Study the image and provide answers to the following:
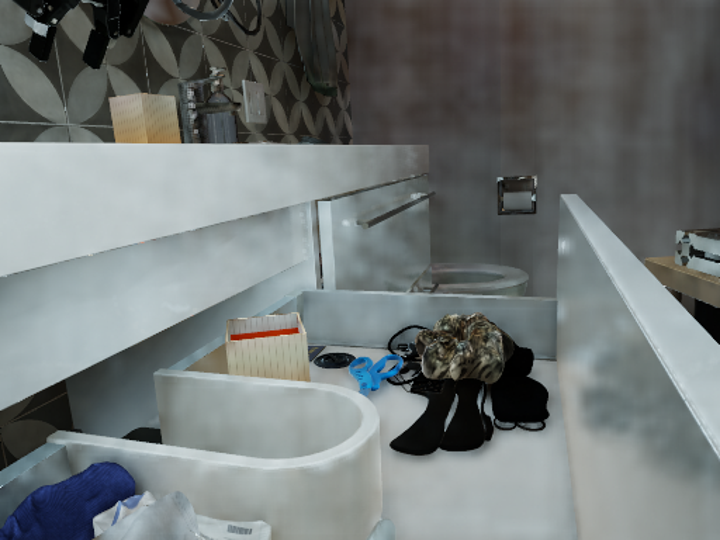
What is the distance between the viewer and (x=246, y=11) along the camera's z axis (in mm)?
1496

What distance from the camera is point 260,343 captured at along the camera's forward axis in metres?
0.475

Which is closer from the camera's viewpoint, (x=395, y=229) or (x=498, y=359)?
(x=498, y=359)

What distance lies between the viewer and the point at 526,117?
7.017 feet

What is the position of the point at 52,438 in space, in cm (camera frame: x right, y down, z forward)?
(-20.4, 11.2, 35.8)

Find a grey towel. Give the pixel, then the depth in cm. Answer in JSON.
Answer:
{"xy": [318, 42], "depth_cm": 177.0}

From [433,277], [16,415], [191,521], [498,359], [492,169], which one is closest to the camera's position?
[191,521]

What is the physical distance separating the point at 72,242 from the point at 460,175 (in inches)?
81.33

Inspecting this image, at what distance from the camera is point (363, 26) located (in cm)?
225.4

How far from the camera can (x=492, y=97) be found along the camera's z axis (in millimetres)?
2161

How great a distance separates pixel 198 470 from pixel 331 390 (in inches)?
4.66

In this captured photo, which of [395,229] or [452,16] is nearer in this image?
[395,229]

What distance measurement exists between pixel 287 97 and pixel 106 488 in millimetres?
1582

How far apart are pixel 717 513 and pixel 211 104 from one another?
116.4cm

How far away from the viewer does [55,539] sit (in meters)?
0.292

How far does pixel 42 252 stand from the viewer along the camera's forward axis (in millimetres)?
303

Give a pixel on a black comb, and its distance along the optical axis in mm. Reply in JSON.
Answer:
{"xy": [429, 438], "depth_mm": 459}

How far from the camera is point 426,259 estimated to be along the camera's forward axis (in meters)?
1.405

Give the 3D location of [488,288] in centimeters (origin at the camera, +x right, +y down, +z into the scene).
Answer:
(41.5, 6.1, 174.0)
